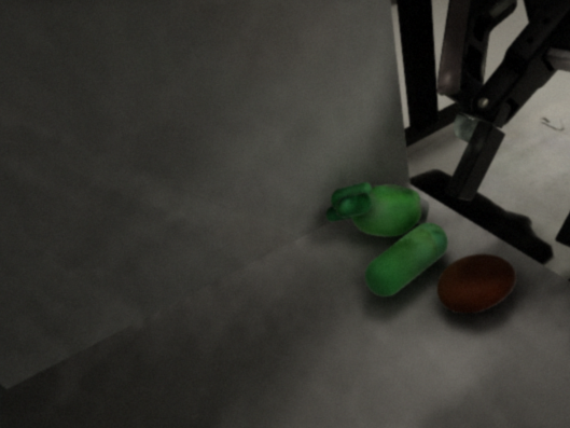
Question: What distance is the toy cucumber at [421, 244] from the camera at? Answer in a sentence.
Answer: The toy cucumber at [421, 244] lies at roughly 22.4cm from the camera.

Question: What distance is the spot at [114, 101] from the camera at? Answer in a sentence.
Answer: The spot at [114, 101] lies at roughly 20.2cm from the camera.

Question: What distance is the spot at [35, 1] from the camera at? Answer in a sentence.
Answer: The spot at [35, 1] lies at roughly 17.3cm from the camera.

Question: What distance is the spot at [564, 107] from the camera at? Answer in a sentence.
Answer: The spot at [564, 107] lies at roughly 145.4cm from the camera.

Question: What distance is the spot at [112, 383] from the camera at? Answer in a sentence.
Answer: The spot at [112, 383] lies at roughly 22.9cm from the camera.

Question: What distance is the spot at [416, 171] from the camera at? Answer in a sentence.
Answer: The spot at [416, 171] lies at roughly 137.6cm from the camera.

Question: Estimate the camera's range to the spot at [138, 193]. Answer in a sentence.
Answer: The z-distance from the camera to the spot at [138, 193] is 22.6cm.

